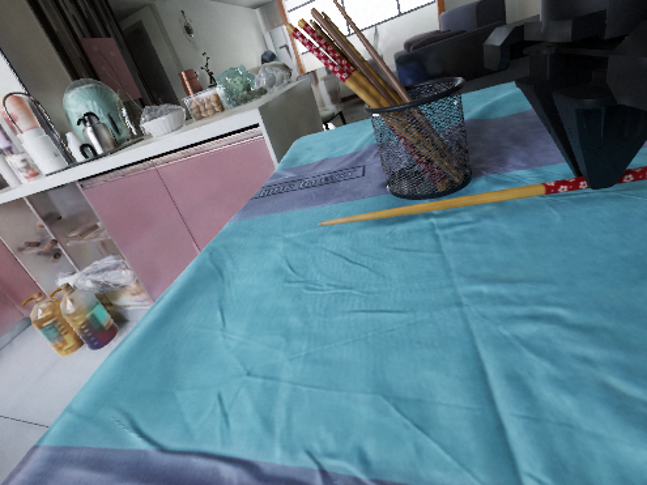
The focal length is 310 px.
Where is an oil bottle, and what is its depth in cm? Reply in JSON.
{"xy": [82, 311], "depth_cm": 140.8}
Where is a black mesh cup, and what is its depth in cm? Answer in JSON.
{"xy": [420, 195], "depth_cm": 30.4}
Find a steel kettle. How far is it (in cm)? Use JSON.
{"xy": [105, 139], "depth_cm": 126.0}
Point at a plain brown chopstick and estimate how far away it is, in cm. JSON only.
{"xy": [314, 11], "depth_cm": 34.2}
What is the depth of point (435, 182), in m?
0.294
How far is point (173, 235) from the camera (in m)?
1.182
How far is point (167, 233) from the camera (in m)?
1.184
